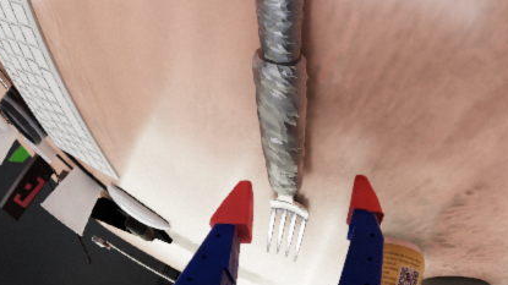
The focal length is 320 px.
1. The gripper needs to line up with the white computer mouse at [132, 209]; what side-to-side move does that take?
Left 22 centimetres.
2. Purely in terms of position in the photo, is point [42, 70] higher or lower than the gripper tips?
Higher.
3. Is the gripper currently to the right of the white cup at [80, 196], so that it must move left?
Yes.
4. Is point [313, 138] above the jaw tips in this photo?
Yes.
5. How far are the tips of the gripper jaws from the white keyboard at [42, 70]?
~21 centimetres.
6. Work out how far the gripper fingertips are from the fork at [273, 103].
~4 centimetres.
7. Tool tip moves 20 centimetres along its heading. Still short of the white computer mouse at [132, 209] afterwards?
No.
